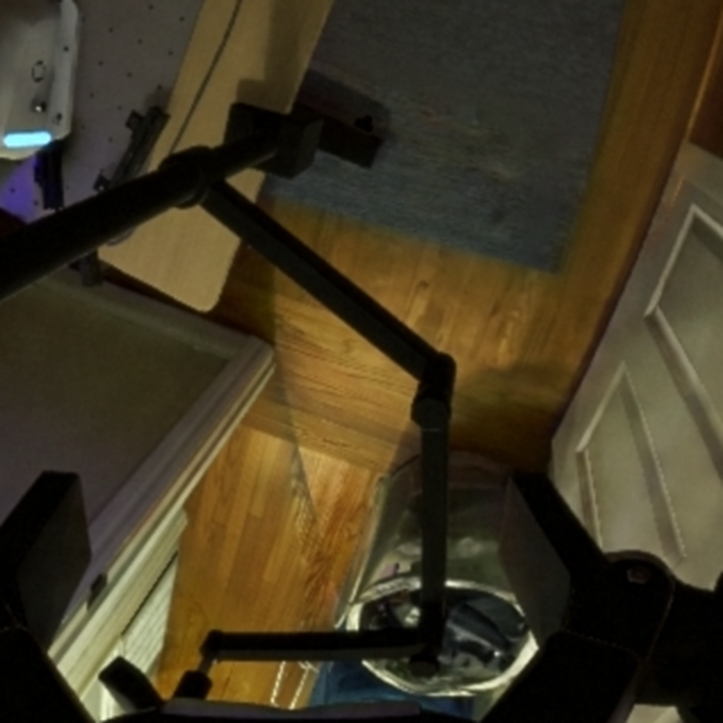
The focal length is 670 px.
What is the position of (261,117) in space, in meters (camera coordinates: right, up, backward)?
(-0.095, 0.235, -0.613)

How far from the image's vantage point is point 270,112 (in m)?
0.614

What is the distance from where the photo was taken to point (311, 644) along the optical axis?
0.593 metres

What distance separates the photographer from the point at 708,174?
111.6 centimetres

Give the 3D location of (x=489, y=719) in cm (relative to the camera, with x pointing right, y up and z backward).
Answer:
(1.4, -3.7, -6.2)

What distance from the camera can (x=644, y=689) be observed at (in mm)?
89

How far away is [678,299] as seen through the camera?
1.130 metres

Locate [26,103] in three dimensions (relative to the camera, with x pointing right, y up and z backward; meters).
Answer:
(-0.352, 0.265, -0.606)

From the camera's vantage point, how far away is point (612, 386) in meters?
1.367

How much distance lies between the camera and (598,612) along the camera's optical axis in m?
0.084

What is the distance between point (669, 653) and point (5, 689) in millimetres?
86

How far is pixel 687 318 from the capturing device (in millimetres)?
1067

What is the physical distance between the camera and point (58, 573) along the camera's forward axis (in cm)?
11.0
